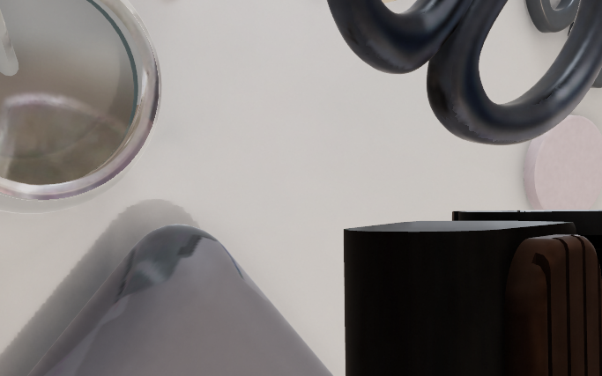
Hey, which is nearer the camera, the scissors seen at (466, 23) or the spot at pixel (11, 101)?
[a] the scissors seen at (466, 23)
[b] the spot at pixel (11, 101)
[a]
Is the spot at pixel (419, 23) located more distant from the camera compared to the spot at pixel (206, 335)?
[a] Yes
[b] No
[b]
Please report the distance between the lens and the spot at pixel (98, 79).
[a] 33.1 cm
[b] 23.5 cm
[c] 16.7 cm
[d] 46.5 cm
[b]
